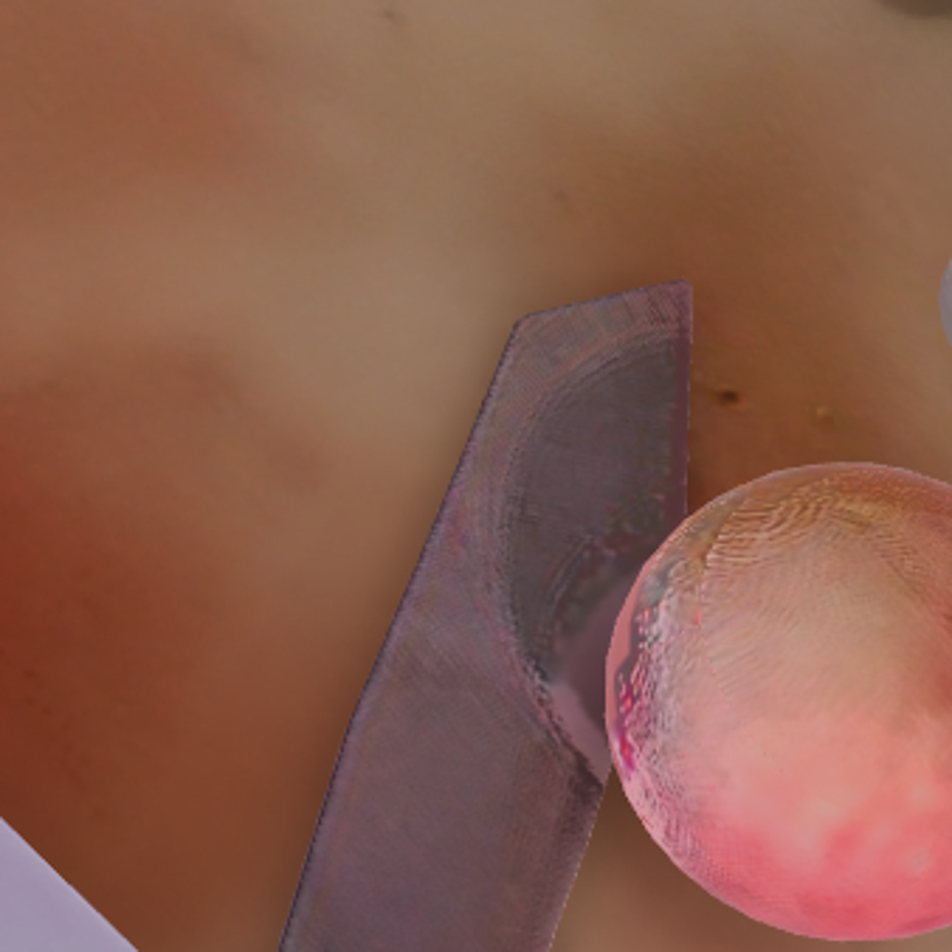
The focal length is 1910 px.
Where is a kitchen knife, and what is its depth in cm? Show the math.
Position in the image: (409, 944)
Edge pixels: (324, 796), (568, 896)
Apparent size = √((568 - 324)² + (896 - 796)²) = 264 px
Real size ≈ 4.2 cm
Depth = focal length × real size / apparent size = 1910 × 4.2 / 264 = 30.4 cm
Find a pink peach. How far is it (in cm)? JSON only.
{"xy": [908, 705], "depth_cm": 26.7}
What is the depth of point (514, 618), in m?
0.332
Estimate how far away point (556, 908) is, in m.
0.304
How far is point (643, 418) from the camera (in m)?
0.361
